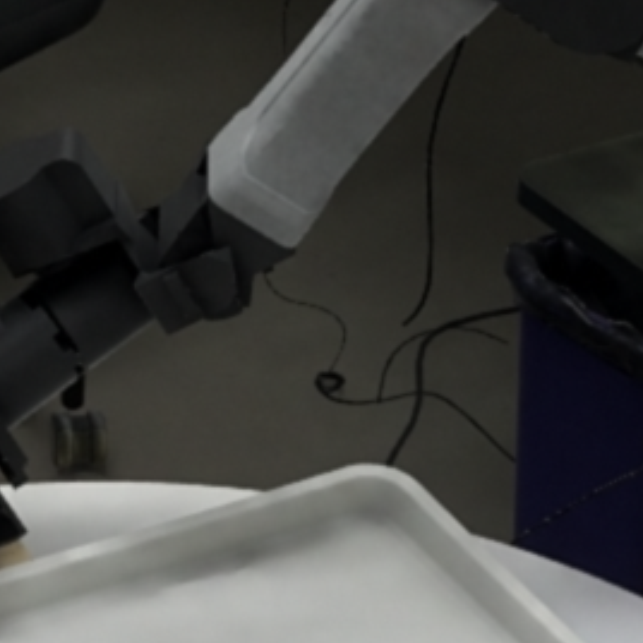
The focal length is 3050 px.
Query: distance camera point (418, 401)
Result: Around 325 centimeters.
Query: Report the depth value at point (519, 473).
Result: Roughly 286 centimeters from the viewpoint.
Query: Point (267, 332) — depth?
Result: Its depth is about 336 centimeters.
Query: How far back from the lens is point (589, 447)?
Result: It's about 277 centimeters away.
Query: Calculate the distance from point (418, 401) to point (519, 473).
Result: Approximately 40 centimeters.
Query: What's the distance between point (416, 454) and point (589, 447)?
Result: Approximately 43 centimeters.
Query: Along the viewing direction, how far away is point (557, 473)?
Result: 282 centimeters from the camera.
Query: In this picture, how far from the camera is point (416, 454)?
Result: It's roughly 317 centimeters from the lens.
